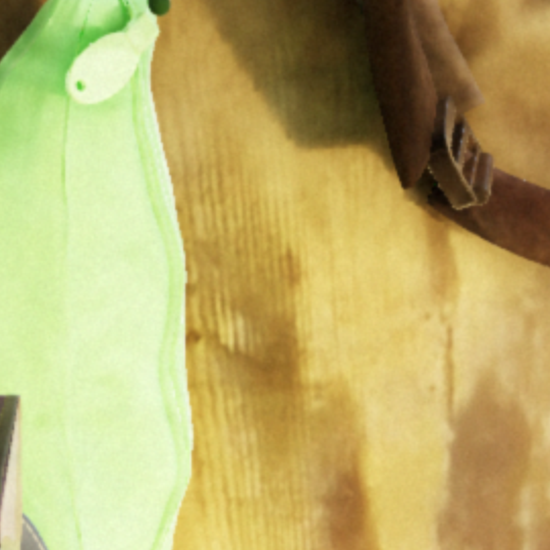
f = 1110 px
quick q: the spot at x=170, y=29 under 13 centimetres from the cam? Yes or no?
No.

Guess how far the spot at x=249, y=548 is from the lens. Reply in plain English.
Approximately 34.4 centimetres.

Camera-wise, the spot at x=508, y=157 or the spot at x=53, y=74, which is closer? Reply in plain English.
The spot at x=53, y=74 is nearer.

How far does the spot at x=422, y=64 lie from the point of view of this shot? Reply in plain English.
Roughly 30.2 centimetres from the viewpoint.

